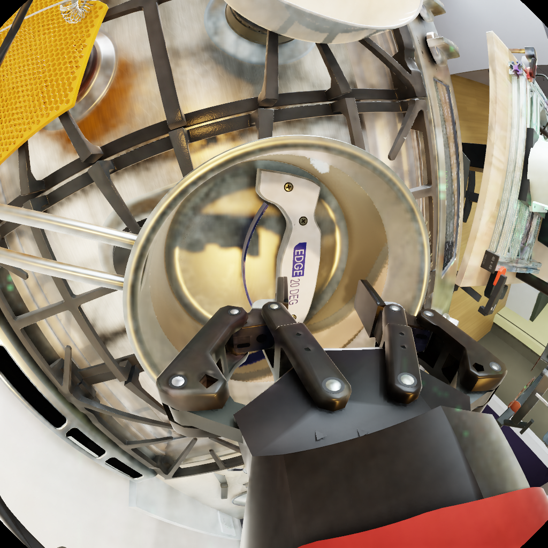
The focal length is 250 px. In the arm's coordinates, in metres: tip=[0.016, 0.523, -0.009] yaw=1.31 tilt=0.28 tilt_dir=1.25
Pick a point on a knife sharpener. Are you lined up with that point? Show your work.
Knife sharpener: at (297, 249)
Going straight down, the gripper lands at: (299, 267)
Error right in the image ≈ -0.002 m
Error up in the image ≈ 0.017 m
Image right, in the arm's axes = (cos(yaw), sin(yaw)) = (cos(1.31), sin(1.31)) = (0.258, 0.966)
Image up, in the arm's axes = (-sin(yaw), cos(yaw)) = (-0.966, 0.258)
Move = error right × image right + error up × image up = -0.002 × (0.258, 0.966) + 0.017 × (-0.966, 0.258) = (-0.017, 0.002) m
New position = tip + move = (0.016, 0.523) + (-0.017, 0.002) = (-0.001, 0.525) m
Distance to move = √((-0.017)² + 0.002²) = 0.017 m
Lined up (within 0.02 m)? 0.017 < 0.02, so yes
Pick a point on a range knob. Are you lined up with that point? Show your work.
Range knob: at (435, 48)
Going straight down, the gripper lands at: (299, 267)
Error right in the image ≈ 0.187 m
Error up in the image ≈ 0.266 m
Image right, in the arm's axes = (cos(yaw), sin(yaw)) = (cos(1.31), sin(1.31)) = (0.258, 0.966)
Image up, in the arm's axes = (-sin(yaw), cos(yaw)) = (-0.966, 0.258)
Move = error right × image right + error up × image up = 0.187 × (0.258, 0.966) + 0.266 × (-0.966, 0.258) = (-0.209, 0.249) m
New position = tip + move = (0.016, 0.523) + (-0.209, 0.249) = (-0.193, 0.772) m
Distance to move = √((-0.209)² + 0.249²) = 0.325 m
Lined up (within 0.02 m)? 0.325 ≥ 0.02, so no
